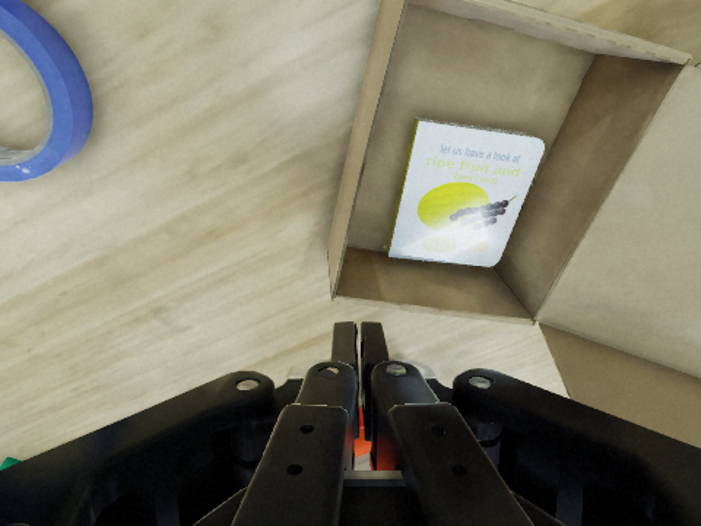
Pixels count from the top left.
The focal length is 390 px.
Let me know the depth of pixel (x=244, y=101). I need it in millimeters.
I'd say 248 millimeters.
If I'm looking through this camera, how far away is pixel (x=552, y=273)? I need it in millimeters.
About 264 millimeters from the camera.
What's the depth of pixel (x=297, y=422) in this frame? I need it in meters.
Approximately 0.065 meters.
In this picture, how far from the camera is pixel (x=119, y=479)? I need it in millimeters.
Estimated at 63 millimeters.
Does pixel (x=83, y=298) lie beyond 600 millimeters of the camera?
Nope.
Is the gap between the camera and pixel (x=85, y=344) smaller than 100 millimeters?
Nope.
